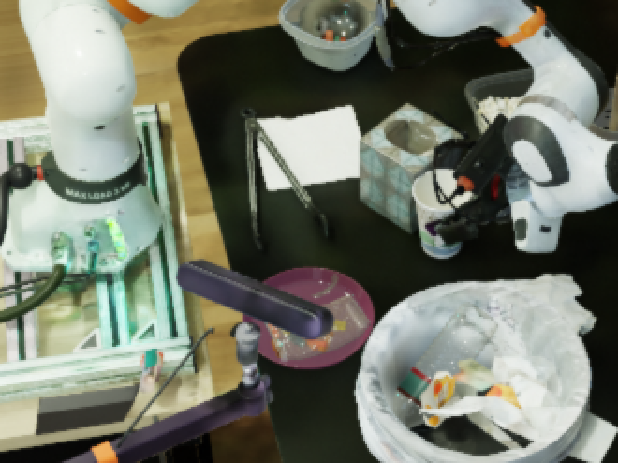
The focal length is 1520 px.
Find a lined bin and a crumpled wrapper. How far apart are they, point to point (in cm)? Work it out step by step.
Lined bin: pixel (381, 377), depth ~ 181.5 cm
Crumpled wrapper: pixel (444, 385), depth ~ 182.1 cm
Offset across the image ~ 7.6 cm
Depth offset = 182.1 - 181.5 = 0.6 cm
Distance = sqrt(offset across the image**2 + depth offset**2) = sqrt(7.6**2 + 0.6**2) = 7.6 cm
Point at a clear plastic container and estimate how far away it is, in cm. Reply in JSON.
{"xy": [287, 17], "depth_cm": 253.4}
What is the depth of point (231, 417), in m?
1.601
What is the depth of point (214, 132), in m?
2.439
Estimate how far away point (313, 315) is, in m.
1.512
